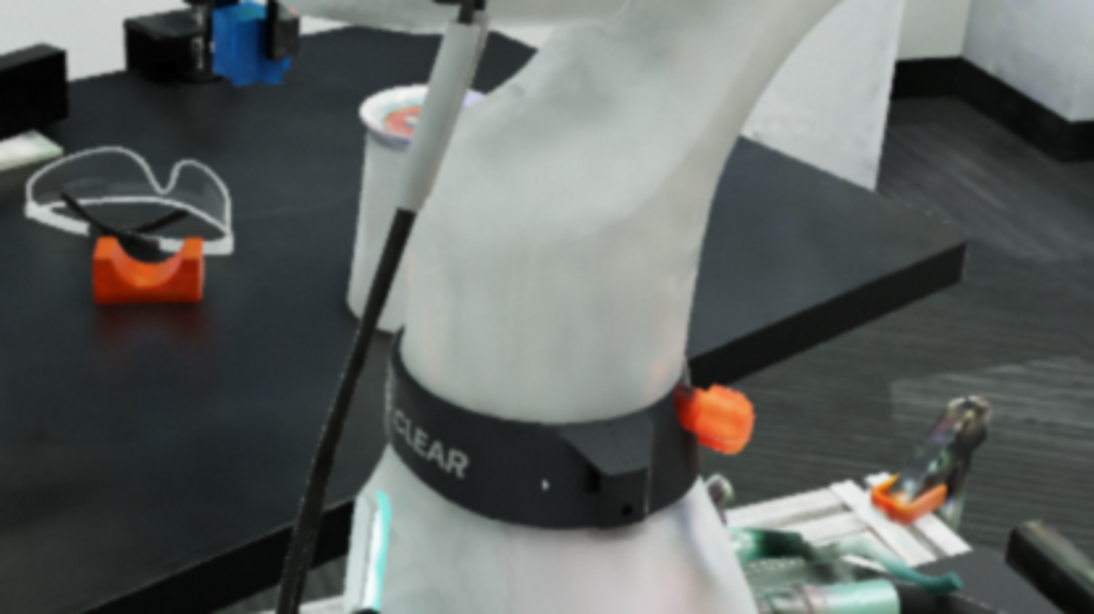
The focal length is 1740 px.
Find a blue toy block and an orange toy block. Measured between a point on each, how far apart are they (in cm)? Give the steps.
Blue toy block: pixel (232, 61), depth ≈ 99.7 cm
Orange toy block: pixel (182, 274), depth ≈ 102.4 cm
Offset in the image plane ≈ 12.9 cm
Depth offset = 102.4 − 99.7 = 2.7 cm
Distance = √(offset in the image plane² + depth offset²) = √(12.9² + 2.7²) = 13.2 cm
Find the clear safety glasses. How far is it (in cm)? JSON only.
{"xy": [190, 182], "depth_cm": 114.1}
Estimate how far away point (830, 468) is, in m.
2.497
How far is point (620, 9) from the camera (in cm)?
59.9
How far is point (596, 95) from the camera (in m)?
0.631
